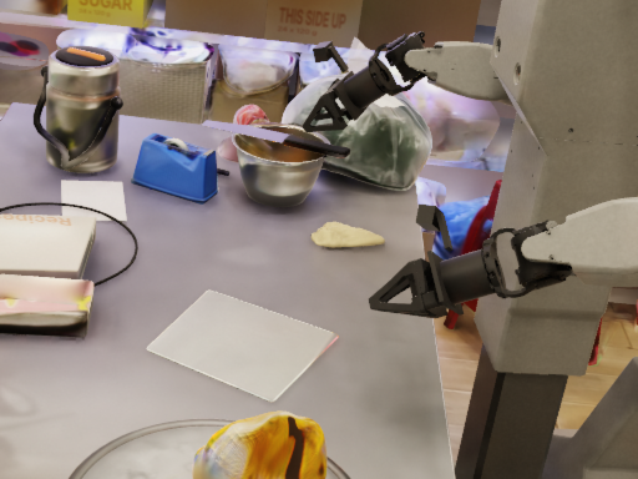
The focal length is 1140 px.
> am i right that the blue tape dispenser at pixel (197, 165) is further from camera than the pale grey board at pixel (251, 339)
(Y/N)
Y
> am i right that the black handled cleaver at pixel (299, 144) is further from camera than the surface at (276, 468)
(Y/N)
Y
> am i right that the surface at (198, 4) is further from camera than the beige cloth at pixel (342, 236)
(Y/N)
Y
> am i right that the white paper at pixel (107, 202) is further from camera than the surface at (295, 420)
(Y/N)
Y
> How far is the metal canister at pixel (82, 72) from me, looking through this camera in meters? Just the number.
1.96
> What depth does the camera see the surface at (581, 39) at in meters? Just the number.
1.57
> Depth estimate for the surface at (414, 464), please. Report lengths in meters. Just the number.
1.42
